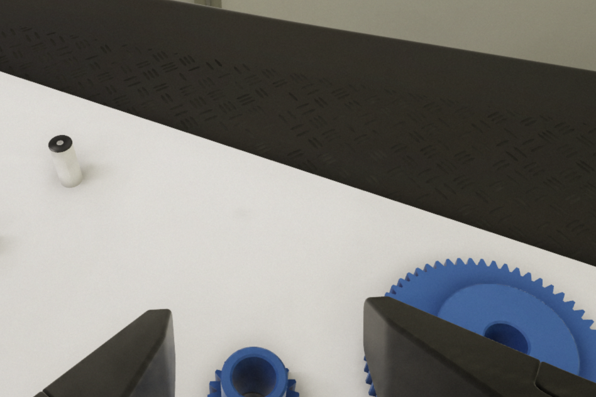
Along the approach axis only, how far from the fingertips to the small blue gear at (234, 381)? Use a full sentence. Along the gripper's pointing direction, the small blue gear at (234, 381) lies ahead of the fingertips by 1.5 inches.
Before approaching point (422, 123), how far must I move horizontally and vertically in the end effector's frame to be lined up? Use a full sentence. The alignment correction needed for point (422, 123) in the tool frame is 2.9 inches right and 0.5 inches up.
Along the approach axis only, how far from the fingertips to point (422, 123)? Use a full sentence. Along the gripper's pointing direction, point (422, 123) lies ahead of the fingertips by 5.4 inches.
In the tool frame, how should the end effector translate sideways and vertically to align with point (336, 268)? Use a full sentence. The in-plane displacement from the gripper axis to point (336, 268) amounts to 1.1 inches right and 0.8 inches down.
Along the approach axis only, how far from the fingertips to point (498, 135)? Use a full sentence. Along the gripper's pointing direction, point (498, 135) lies ahead of the fingertips by 5.2 inches.
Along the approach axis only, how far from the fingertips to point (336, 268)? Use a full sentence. Along the gripper's pointing direction, point (336, 268) lies ahead of the fingertips by 3.1 inches.
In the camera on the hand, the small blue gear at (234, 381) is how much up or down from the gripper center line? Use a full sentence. To bring the jaws onto the small blue gear at (234, 381) vertically in the wrist view, the gripper should travel 1.3 inches down.
